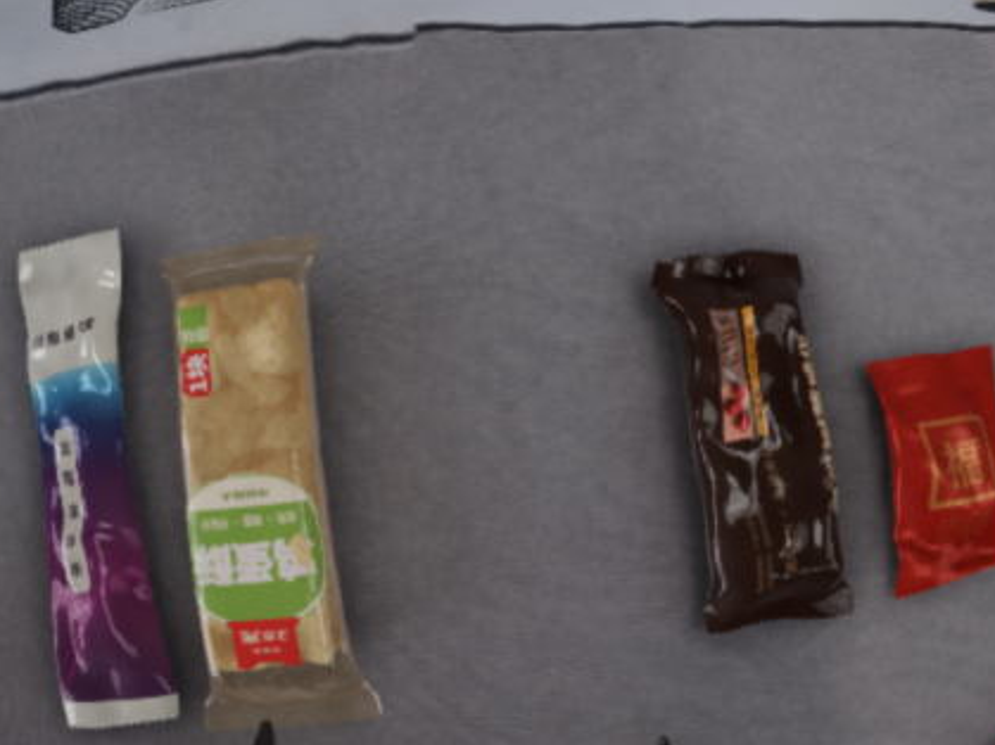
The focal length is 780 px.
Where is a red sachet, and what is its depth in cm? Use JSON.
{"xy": [970, 456], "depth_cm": 21.8}
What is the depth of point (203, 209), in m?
0.259
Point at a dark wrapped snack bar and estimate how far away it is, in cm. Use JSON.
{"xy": [739, 309], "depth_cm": 22.4}
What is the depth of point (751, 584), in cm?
20.6
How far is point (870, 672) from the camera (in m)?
0.213
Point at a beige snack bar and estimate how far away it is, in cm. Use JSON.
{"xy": [238, 347], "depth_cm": 21.5}
